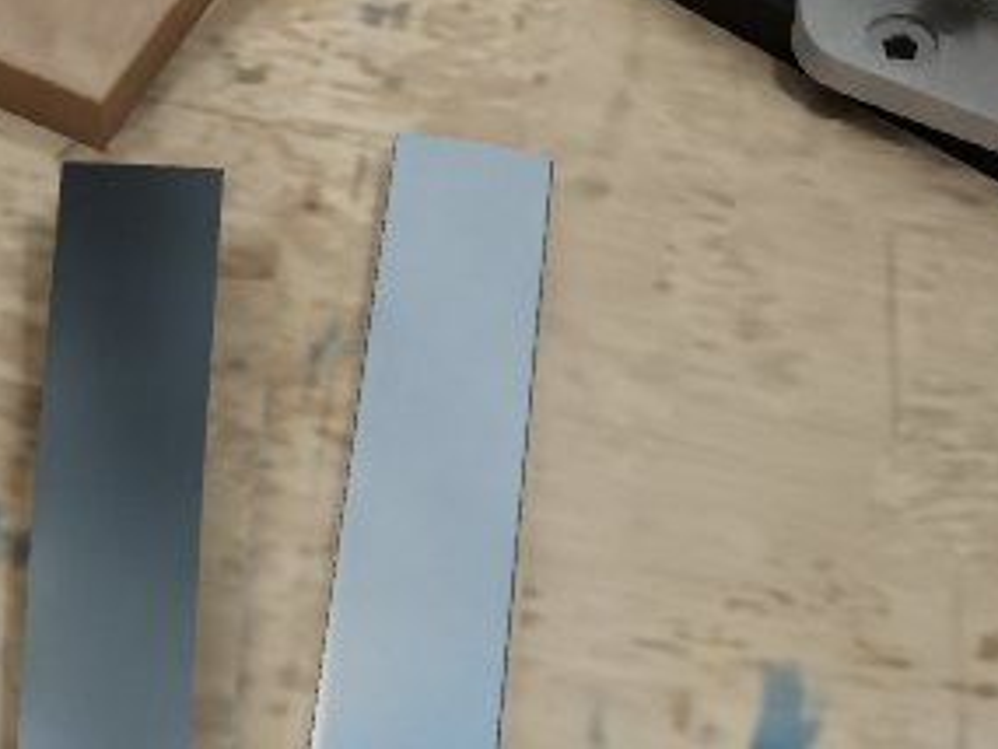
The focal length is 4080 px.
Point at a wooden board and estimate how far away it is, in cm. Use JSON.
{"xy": [33, 22], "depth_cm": 92.8}
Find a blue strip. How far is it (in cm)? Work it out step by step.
Pixel: (446, 428)
Edge pixels: (354, 440), (525, 456)
Apparent size = sqrt((525 - 354)**2 + (456 - 440)**2) = 172 px
True size ~ 3.6 cm
Depth = focal length * true size / apparent size = 4080 * 3.6 / 172 = 85.4 cm
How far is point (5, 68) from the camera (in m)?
0.921
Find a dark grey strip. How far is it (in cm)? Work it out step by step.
Pixel: (106, 509)
Edge pixels: (38, 453), (202, 462)
Apparent size = sqrt((202 - 38)**2 + (462 - 453)**2) = 164 px
True size ~ 3.4 cm
Depth = focal length * true size / apparent size = 4080 * 3.4 / 164 = 84.6 cm
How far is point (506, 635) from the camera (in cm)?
83.8
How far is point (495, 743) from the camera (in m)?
0.820
